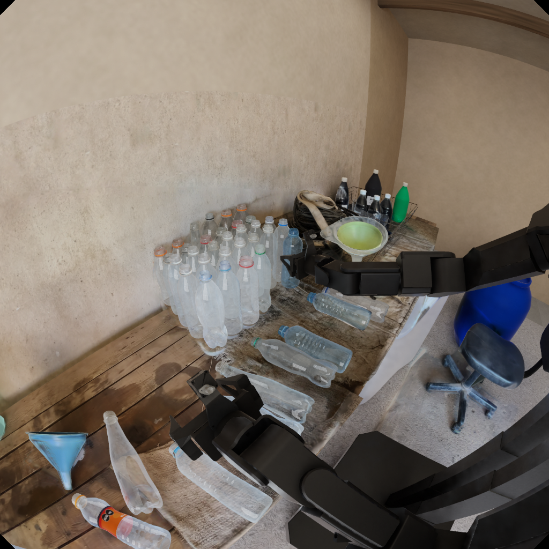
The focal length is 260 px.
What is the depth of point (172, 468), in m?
0.387
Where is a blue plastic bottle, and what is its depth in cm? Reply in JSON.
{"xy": [289, 245], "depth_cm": 75.4}
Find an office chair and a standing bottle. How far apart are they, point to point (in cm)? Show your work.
Office chair: pixel (489, 353), depth: about 99.1 cm
Standing bottle: pixel (214, 313), depth: about 58.5 cm
Difference across the image: about 130.7 cm
Depth difference = 99.1 - 58.5 = 40.6 cm
Distance = sqrt(difference across the image^2 + depth difference^2) = sqrt(130.7^2 + 40.6^2) = 136.9 cm
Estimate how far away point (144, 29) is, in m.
0.390
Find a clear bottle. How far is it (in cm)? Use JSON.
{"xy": [162, 538], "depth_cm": 23.7}
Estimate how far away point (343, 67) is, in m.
1.115
